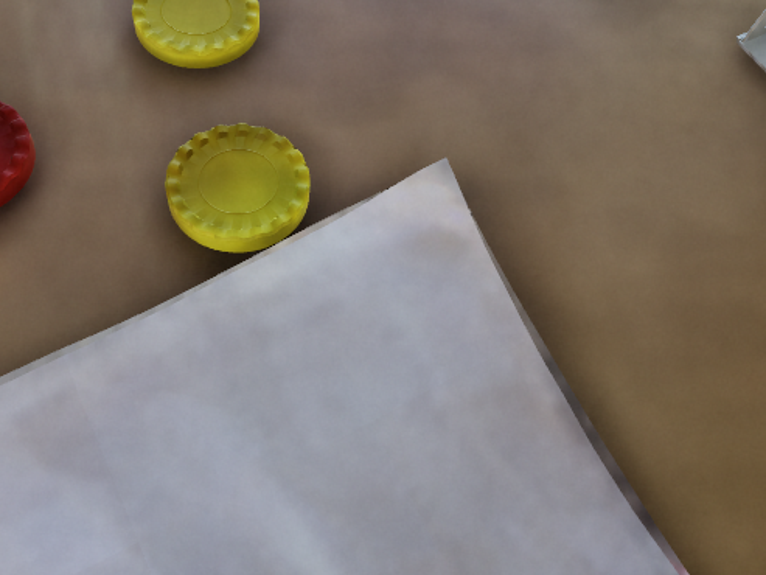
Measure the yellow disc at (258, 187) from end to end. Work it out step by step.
Physical size ≈ 3.1 cm
Endpoints: (164, 187), (309, 187)
Size in pixels = 309 - 164 = 145 px
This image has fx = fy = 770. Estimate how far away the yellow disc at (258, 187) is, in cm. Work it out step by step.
Distance from the camera = focal length * physical size / size in pixels = 770 * 3.1 / 145 = 16.5 cm
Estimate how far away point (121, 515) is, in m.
0.12
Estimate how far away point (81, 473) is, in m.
0.13
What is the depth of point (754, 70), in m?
0.22
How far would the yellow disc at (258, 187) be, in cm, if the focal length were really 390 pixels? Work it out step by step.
Distance from the camera = focal length * physical size / size in pixels = 390 * 3.1 / 145 = 8.3 cm
